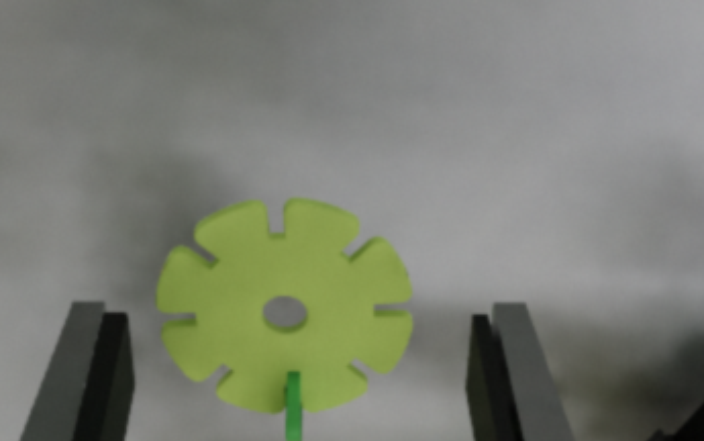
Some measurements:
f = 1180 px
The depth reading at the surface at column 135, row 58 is 7.4 in.
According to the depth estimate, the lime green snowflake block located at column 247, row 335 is 5.9 in from the camera.
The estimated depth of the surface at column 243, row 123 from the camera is 7.9 in.
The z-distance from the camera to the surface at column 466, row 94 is 8.4 in.
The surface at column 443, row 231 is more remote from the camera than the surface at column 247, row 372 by 2.9 in.
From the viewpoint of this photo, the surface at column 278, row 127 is 8.0 in away.
